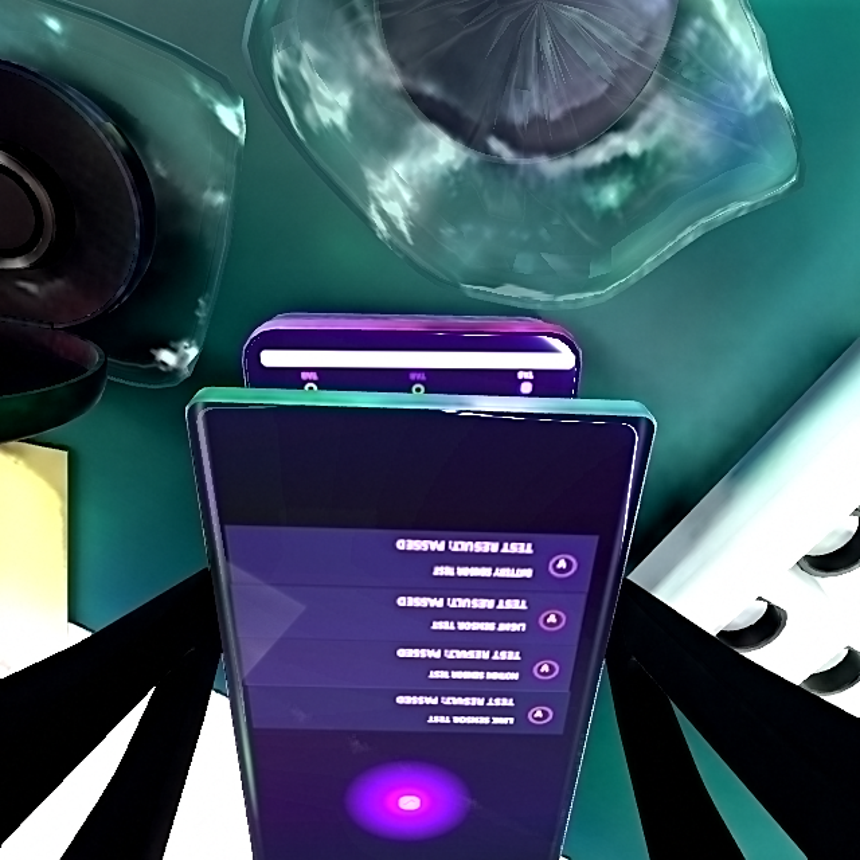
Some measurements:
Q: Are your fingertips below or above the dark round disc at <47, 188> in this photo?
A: below
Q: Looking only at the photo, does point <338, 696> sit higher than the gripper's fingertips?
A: no
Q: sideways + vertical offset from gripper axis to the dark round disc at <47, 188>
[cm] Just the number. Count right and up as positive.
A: [-7.5, 7.0]
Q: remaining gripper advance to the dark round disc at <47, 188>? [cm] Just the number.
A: 4.2
